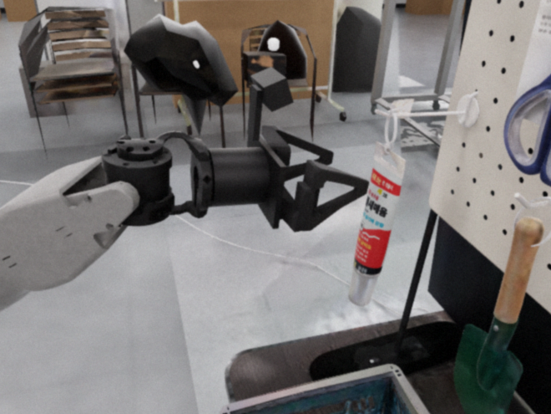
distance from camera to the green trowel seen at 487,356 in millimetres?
Approximately 398 mm.
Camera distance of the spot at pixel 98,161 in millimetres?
It's 459 mm away.
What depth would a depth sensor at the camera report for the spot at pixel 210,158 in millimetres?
Close to 436 mm.
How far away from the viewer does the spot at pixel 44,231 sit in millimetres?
It's 413 mm away.
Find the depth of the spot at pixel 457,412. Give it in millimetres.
634 mm from the camera.
